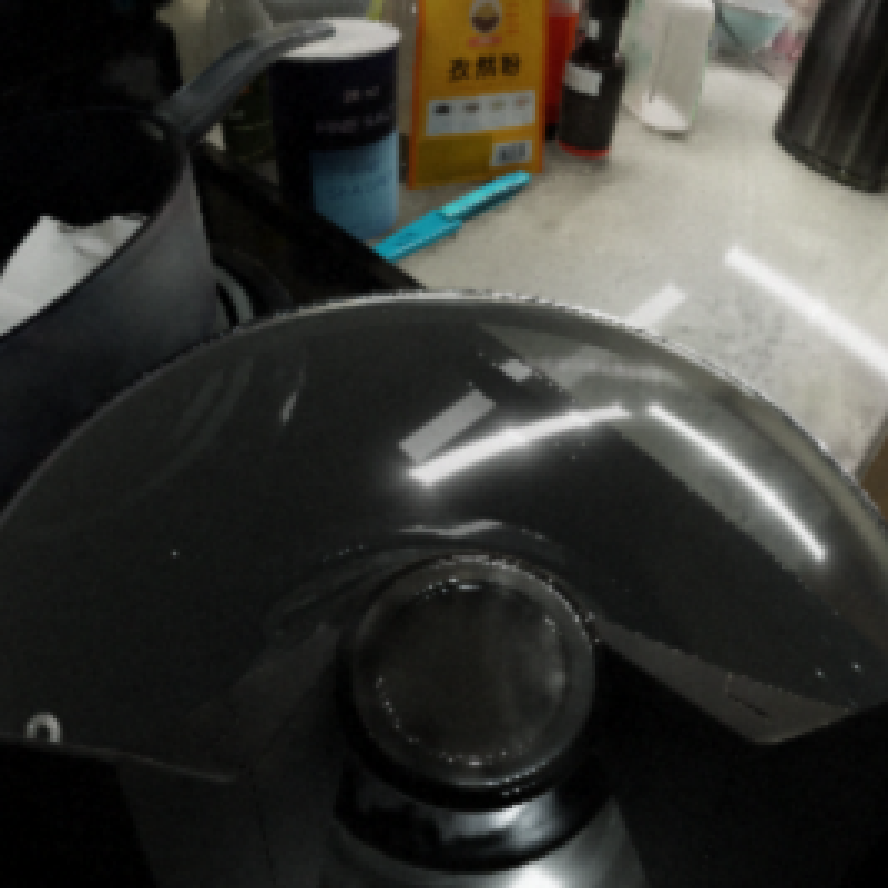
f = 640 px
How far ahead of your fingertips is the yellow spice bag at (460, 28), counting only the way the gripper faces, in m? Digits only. 0.326
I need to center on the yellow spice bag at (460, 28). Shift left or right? right
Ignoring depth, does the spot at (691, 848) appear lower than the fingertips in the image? yes
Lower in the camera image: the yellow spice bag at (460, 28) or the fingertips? the fingertips
